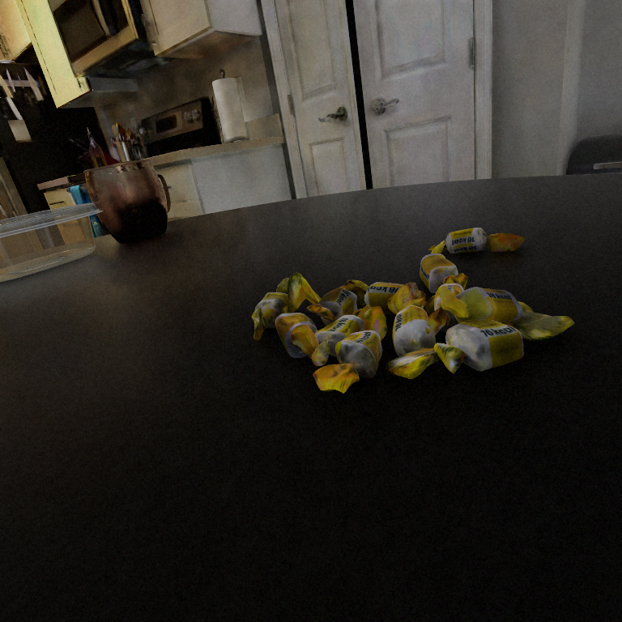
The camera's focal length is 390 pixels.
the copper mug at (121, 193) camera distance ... 49.9 centimetres
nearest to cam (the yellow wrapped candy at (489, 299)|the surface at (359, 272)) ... the yellow wrapped candy at (489, 299)
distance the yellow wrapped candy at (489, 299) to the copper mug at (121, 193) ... 49.5 centimetres
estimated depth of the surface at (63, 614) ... 8.2 centimetres
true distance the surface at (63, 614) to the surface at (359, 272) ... 20.9 centimetres
